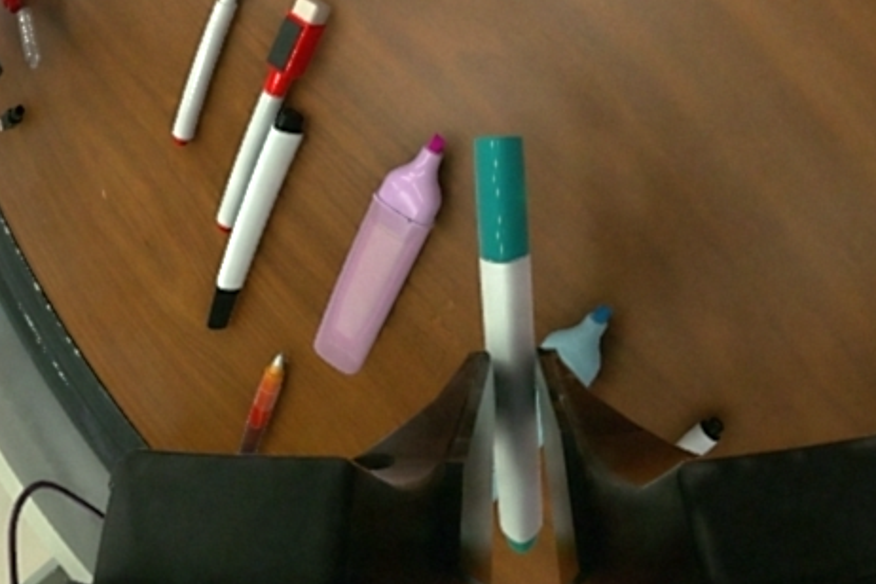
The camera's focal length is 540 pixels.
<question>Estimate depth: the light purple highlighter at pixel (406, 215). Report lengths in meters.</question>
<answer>about 0.184 meters</answer>
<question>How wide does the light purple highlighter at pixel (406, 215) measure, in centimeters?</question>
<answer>about 2.3 centimeters</answer>
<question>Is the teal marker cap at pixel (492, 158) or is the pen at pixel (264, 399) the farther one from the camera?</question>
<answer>the pen</answer>
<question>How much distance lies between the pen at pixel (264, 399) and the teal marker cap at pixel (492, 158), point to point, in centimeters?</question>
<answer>about 19.4 centimeters</answer>
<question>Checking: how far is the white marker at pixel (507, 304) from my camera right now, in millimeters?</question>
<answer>about 133 millimeters</answer>
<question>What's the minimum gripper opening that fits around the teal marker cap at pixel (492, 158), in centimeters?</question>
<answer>about 1.2 centimeters</answer>
